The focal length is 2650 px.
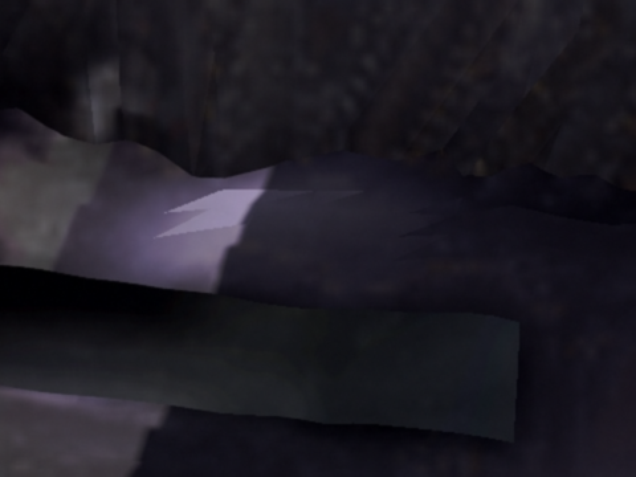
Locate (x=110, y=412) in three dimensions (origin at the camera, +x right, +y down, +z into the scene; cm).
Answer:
(-3.4, 2.9, 44.0)

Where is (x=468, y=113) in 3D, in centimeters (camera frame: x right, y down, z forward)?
(2.8, -2.3, 48.8)

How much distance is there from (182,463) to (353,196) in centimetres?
7.7

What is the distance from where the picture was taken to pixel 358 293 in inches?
18.20

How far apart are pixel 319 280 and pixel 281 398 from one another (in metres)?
0.04

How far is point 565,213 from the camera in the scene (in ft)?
1.59

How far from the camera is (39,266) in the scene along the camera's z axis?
0.48 metres

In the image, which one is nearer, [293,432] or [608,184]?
[293,432]

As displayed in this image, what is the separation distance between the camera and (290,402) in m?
0.44

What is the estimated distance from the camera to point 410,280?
461mm

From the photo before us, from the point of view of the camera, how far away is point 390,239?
473mm

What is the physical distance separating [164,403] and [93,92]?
82 mm

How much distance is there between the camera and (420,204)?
0.48m

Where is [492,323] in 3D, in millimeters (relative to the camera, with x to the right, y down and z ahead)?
(29, 14, 444)

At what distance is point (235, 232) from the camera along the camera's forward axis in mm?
477

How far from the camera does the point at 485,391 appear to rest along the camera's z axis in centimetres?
43.6

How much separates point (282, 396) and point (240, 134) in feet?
0.24

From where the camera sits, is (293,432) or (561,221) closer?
(293,432)

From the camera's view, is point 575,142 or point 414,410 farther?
point 575,142

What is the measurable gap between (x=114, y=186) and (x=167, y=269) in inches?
1.15
